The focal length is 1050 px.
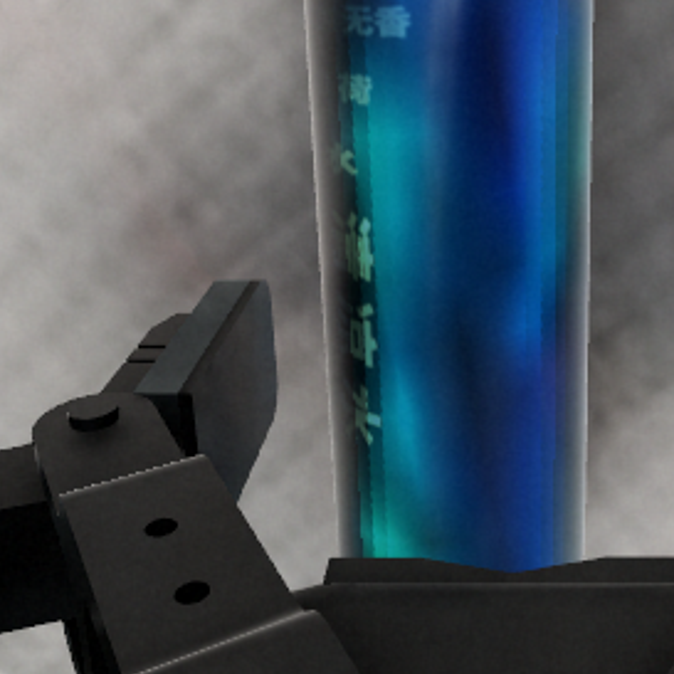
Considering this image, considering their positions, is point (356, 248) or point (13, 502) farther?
point (356, 248)

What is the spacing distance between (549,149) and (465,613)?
68 mm

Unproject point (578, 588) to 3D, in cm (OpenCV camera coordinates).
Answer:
(1.9, 2.0, 8.5)

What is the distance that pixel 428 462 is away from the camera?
147 millimetres

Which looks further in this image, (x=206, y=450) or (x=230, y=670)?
(x=206, y=450)

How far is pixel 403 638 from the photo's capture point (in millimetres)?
82

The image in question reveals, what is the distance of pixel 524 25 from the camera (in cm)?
12.4

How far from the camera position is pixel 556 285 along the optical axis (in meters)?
0.140

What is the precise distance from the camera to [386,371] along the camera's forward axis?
14.5 cm

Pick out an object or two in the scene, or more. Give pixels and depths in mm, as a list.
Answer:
- blue bottle [430, 53]: 124 mm

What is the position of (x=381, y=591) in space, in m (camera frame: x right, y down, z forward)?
(0.004, 0.020, 0.087)

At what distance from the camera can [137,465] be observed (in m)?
0.106

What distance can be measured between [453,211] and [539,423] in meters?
0.034

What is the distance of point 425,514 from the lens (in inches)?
5.93

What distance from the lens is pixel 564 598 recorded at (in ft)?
0.275

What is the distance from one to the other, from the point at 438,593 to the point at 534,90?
0.068 metres
